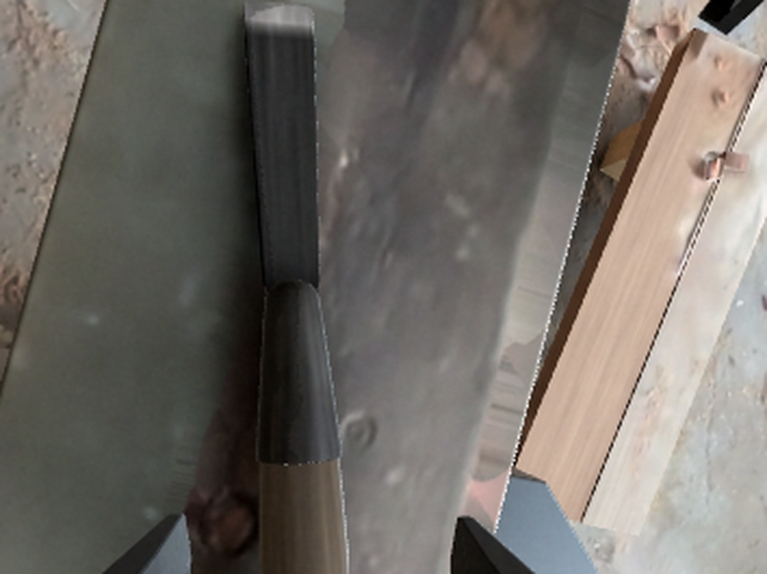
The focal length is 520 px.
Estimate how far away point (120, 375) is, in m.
0.16
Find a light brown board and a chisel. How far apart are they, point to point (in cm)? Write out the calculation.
Light brown board: pixel (575, 427), depth ≈ 55.3 cm
Chisel: pixel (306, 542), depth ≈ 14.4 cm
Gap in the image plane ≈ 28.2 cm
Depth gap = 55.3 - 14.4 = 40.9 cm
Total distance = √(gap in the image plane² + depth gap²) = √(28.2² + 40.9²) = 49.7 cm
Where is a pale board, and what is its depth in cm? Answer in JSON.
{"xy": [642, 414], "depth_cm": 56.6}
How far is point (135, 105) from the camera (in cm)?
16.0
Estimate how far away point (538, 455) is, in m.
0.55
